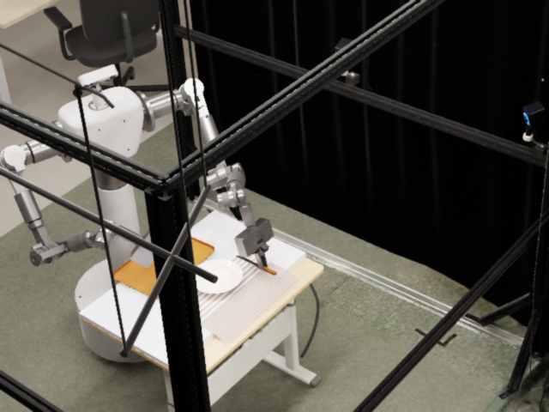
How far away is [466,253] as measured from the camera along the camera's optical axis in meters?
5.375

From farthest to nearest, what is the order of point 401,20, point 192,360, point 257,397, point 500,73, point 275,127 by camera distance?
1. point 275,127
2. point 257,397
3. point 500,73
4. point 401,20
5. point 192,360

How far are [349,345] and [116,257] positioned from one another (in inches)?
44.45

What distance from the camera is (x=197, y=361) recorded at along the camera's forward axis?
285.7 cm

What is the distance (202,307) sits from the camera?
14.614ft

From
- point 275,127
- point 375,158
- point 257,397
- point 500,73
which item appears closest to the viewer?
point 500,73

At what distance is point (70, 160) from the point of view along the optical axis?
4583mm

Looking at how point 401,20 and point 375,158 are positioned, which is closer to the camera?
point 401,20

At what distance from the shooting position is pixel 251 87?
577.7 centimetres

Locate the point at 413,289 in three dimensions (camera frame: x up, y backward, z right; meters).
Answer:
(-0.400, -5.495, 0.666)

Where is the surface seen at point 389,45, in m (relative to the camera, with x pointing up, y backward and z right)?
(0.704, -5.036, 0.501)

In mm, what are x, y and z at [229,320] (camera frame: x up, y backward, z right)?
(-437, -4388, -172)

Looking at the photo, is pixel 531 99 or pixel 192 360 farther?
pixel 531 99

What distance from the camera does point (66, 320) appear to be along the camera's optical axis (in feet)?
17.904

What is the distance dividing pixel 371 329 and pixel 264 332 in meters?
0.740

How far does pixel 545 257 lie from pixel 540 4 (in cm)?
103.2

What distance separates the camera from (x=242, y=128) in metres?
2.692

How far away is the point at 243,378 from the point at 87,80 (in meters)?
1.520

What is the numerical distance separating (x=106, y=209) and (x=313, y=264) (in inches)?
35.84

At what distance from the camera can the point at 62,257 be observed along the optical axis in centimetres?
583.4

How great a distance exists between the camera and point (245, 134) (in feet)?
8.833

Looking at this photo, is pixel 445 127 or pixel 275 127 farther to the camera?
pixel 275 127

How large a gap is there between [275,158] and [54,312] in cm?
136.8
